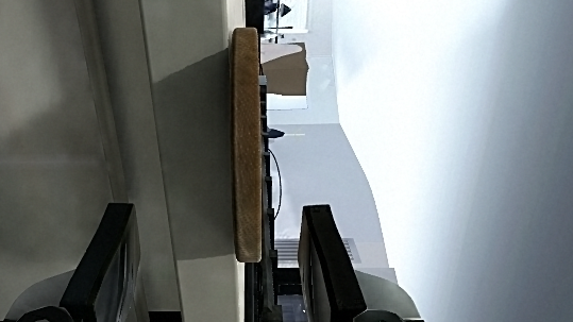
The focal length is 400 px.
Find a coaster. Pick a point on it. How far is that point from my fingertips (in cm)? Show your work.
Where the fingertips would meet: at (219, 224), depth ≈ 12.0 cm
Coaster: at (248, 154), depth ≈ 12.6 cm
Ahead = object depth - fingertip depth = 12.6 - 12.0 = 0.6 cm
Right of the fingertips ≈ 0.9 cm
Down from the fingertips ≈ -2.0 cm
Total distance = sqrt(ahead^2 + right^2 + down^2) = sqrt(0.6^2 + 0.9^2 + (-2.0)^2) = 2.3 cm
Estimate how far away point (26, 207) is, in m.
0.200
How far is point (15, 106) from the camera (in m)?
0.176
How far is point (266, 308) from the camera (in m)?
0.292
